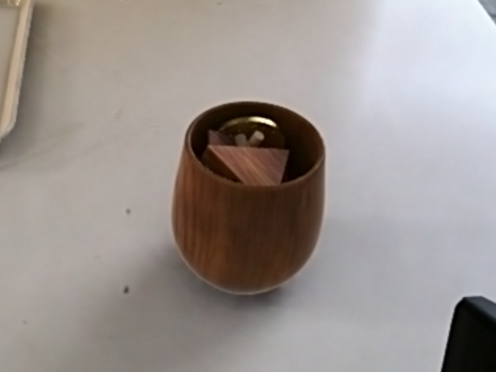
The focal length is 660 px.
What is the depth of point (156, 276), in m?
0.337
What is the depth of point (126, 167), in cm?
40.6
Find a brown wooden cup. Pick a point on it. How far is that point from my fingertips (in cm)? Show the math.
Where the fingertips would meet: pixel (194, 350), depth ≈ 11.7 cm
Brown wooden cup: pixel (234, 229), depth ≈ 28.5 cm
Forward = object depth − fingertip depth = 28.5 − 11.7 = 16.8 cm
Right of the fingertips ≈ 2.1 cm
Down from the fingertips ≈ 0.4 cm
Straight-line distance = √(forward² + right² + down²) = √(16.8² + 2.1² + 0.4²) = 16.9 cm
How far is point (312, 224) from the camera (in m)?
0.297
